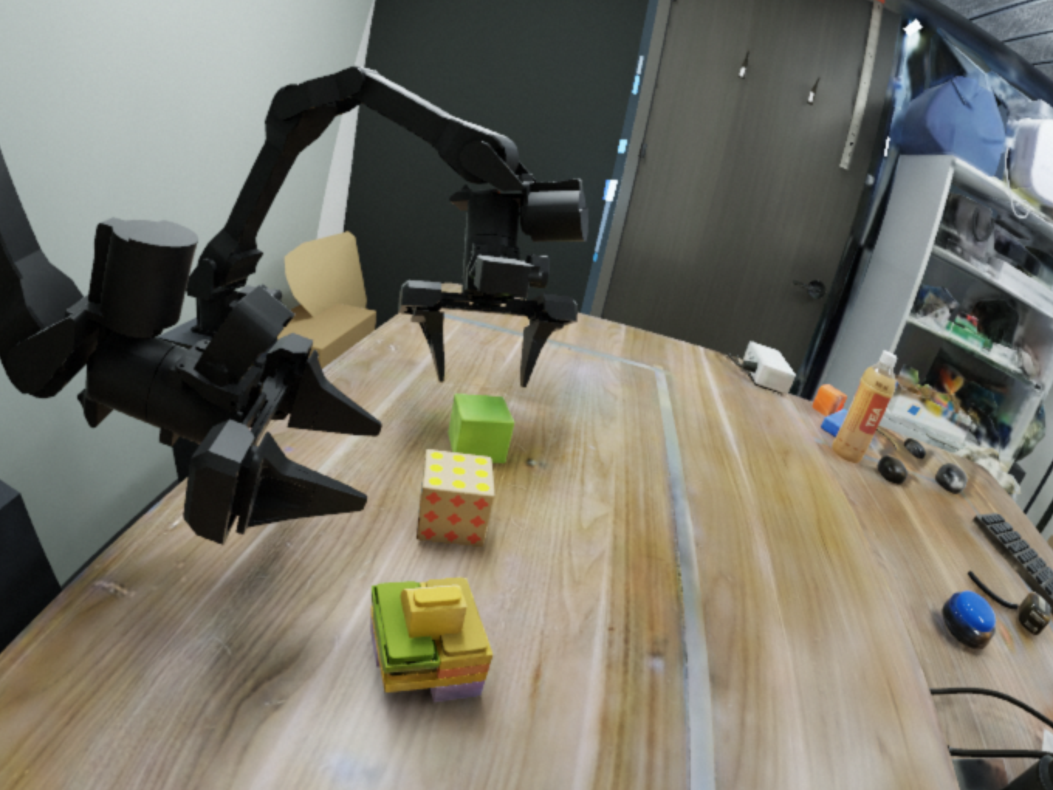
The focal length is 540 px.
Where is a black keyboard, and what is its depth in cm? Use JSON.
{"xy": [1022, 555], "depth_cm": 58.1}
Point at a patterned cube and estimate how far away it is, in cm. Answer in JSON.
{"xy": [454, 477], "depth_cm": 43.1}
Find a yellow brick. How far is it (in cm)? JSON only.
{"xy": [423, 611], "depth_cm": 28.3}
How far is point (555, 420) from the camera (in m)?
0.664
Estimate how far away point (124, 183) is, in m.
1.005
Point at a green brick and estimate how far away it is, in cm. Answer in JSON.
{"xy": [389, 595], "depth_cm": 31.8}
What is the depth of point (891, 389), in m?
0.730
